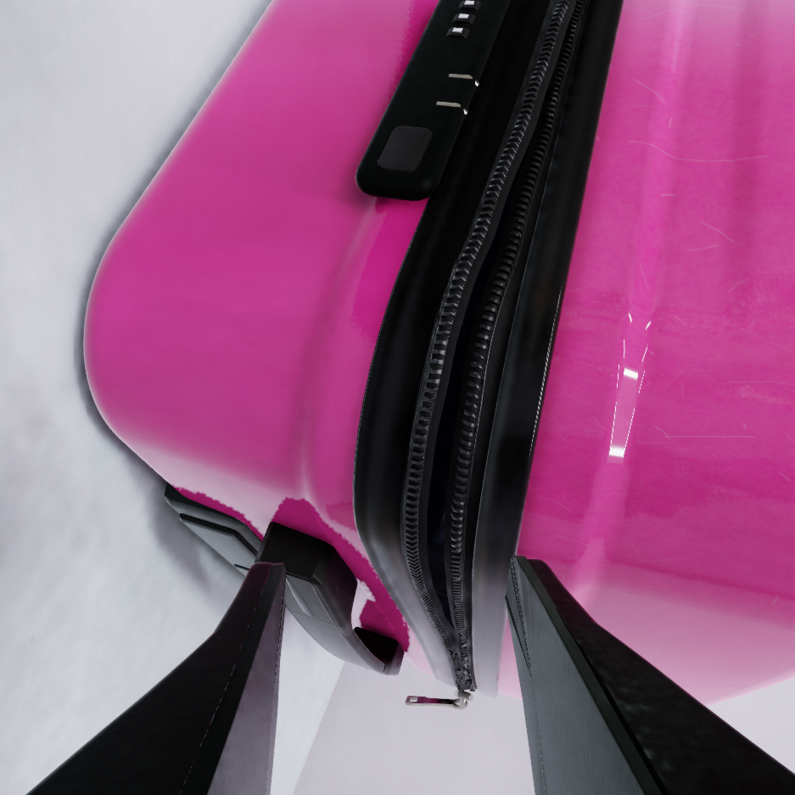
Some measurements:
Which is nearer to the fingers' tips: point column 678, row 4 or point column 428, row 294? Reply in plain English. -> Point column 428, row 294 is nearer.
find the forward offset of point column 269, row 381 from the fingertips along the gripper's axis
Report lengths in metres. Reply in plain English. -> Something like 0.06 m.
In the wrist cam view, is point column 269, row 381 up or down from where the gripper points, and by how much, in metres? Reply in plain English. -> Nudge it 0.04 m up.
is point column 269, row 381 more right than the gripper fingers -> no
